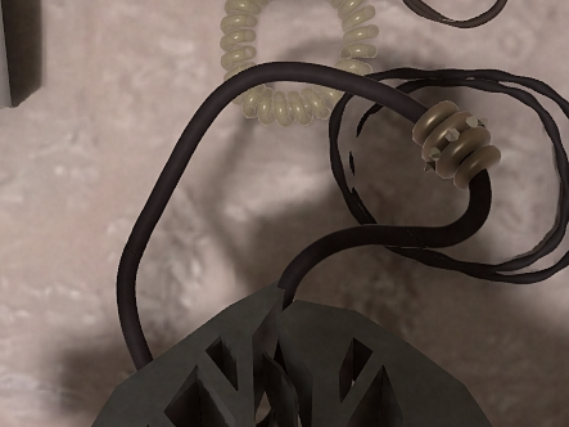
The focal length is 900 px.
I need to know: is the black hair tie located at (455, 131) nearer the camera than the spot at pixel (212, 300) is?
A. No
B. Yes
B
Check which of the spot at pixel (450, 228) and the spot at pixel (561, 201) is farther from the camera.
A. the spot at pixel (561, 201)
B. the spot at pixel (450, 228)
A
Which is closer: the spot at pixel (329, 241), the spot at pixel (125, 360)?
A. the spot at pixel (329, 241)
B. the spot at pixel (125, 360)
A
